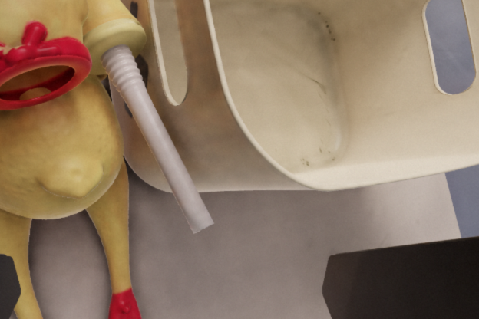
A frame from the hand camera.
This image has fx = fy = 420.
Is the gripper to the left of the spot at pixel column 67, row 297 in the image? Write 1 for yes and 0 for no.
=> 0
How big is the gap between the gripper tips and the spot at pixel column 329, row 48? Answer in centimeters.
=> 35.4 cm
Determine if the end effector, advanced 6 cm along its pointing direction, would still be short of the spot at pixel column 67, row 297. Write 1 for yes and 0 for no.
=> 1
